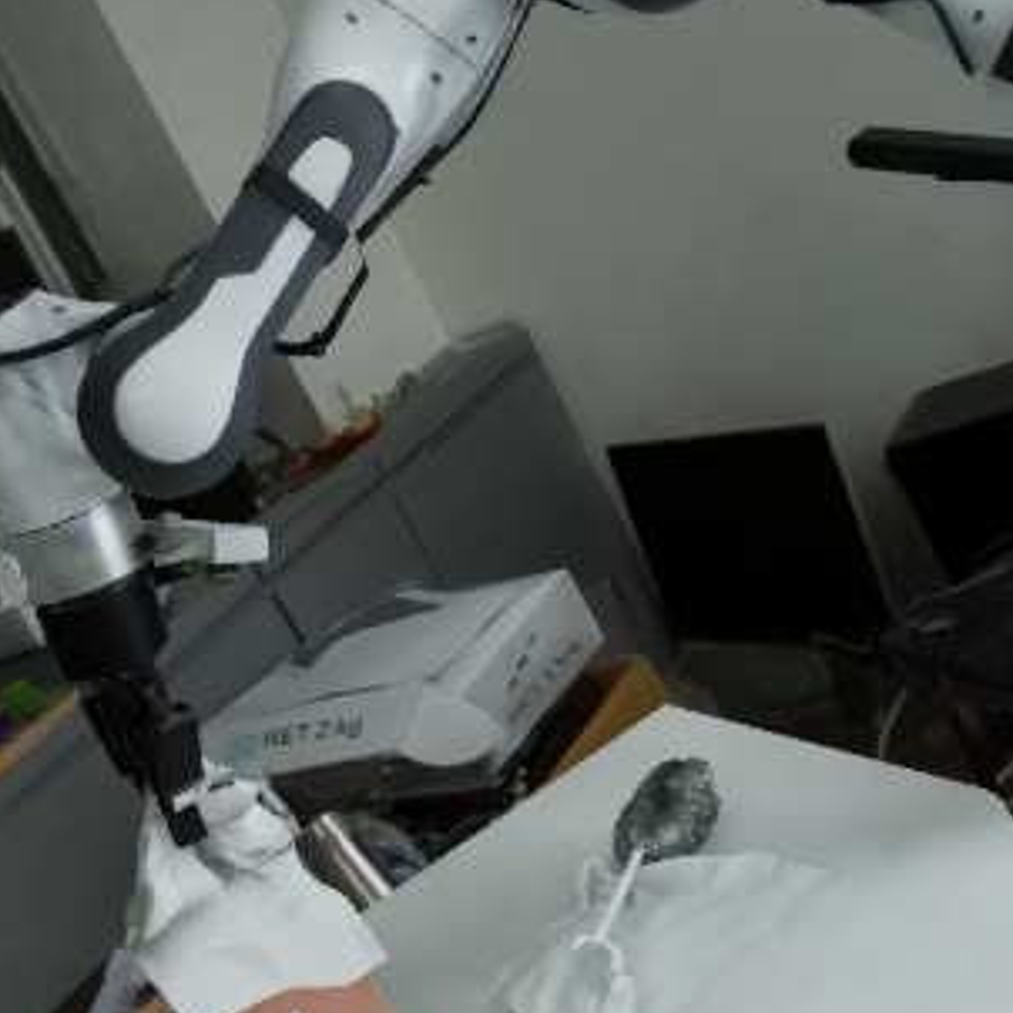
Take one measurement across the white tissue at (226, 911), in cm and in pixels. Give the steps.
True span ≈ 14.7 cm
Edges: (144, 809), (288, 989)
Span in pixels = √((288 − 144)² + (989 − 809)²) = 231 px
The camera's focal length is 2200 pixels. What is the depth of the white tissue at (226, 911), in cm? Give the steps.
Depth = focal length × true span ÷ span in pixels = 2200 × 14.7 ÷ 231 = 140.0 cm
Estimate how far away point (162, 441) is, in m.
1.227
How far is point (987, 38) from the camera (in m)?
1.308
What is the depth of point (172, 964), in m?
1.395
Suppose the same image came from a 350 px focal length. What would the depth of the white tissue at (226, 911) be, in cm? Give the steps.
Depth = focal length × true span ÷ span in pixels = 350 × 14.7 ÷ 231 = 22.3 cm
